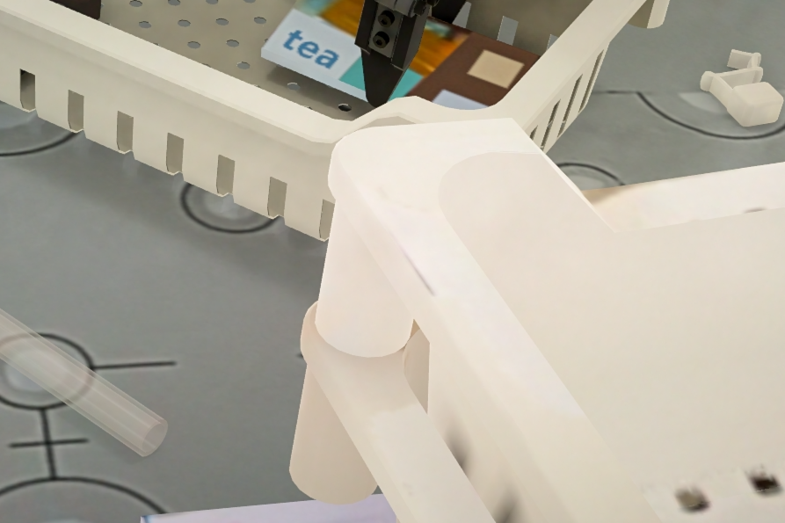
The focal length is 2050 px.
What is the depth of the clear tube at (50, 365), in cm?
63.5
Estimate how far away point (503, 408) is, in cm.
31.1
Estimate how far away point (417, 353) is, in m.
0.386
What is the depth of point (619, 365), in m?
0.408
